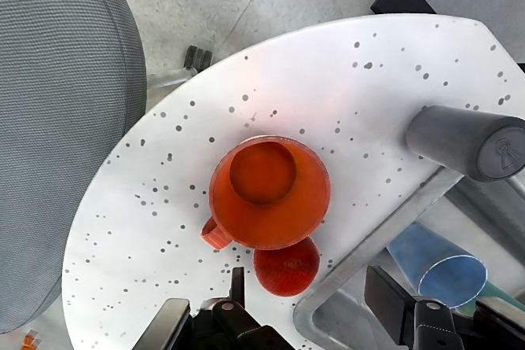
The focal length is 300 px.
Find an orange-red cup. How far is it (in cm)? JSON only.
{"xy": [256, 204], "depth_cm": 18.4}
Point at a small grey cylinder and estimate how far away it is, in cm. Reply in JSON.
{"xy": [487, 144], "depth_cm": 12.0}
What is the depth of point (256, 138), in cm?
13.1
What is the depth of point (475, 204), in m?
0.263
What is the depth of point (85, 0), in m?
0.224
